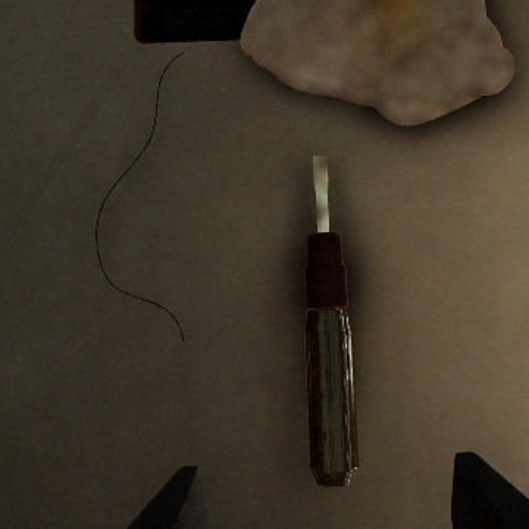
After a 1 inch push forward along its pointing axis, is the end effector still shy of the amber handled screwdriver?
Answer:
yes
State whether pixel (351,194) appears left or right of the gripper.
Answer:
right
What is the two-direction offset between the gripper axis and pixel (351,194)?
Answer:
right 0.4 inches; up 0.6 inches
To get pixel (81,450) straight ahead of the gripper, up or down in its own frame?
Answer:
down
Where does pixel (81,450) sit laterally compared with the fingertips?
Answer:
left 2.5 inches
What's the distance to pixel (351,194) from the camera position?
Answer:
7.3 inches
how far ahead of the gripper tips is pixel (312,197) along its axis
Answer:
3.7 inches
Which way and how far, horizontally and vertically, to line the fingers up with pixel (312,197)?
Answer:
left 0.0 inches; up 0.6 inches
